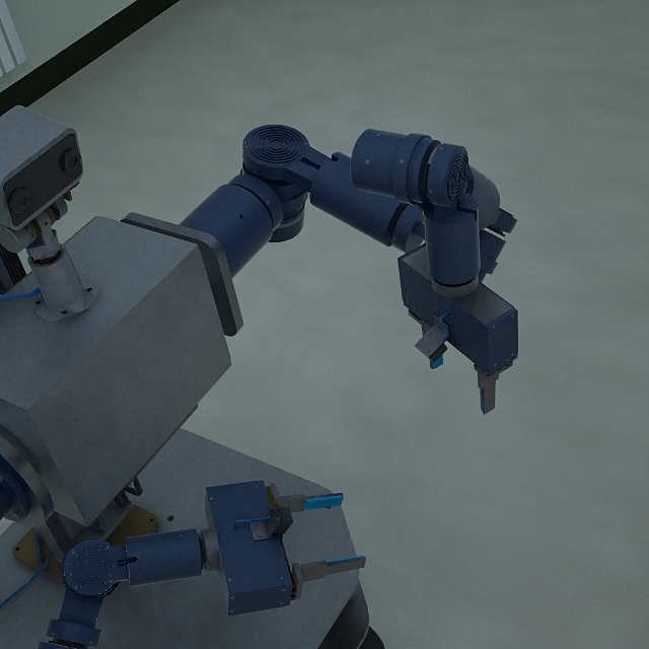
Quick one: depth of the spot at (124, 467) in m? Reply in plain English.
The depth is 1.149 m.
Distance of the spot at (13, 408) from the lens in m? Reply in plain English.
1.002 m.
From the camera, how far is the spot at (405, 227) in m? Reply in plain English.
The camera is 1.249 m from the spot at (405, 227).
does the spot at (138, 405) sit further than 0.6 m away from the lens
yes
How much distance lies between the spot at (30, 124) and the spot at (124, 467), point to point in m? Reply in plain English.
It's about 0.416 m.
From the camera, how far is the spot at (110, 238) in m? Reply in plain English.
The depth is 1.188 m.
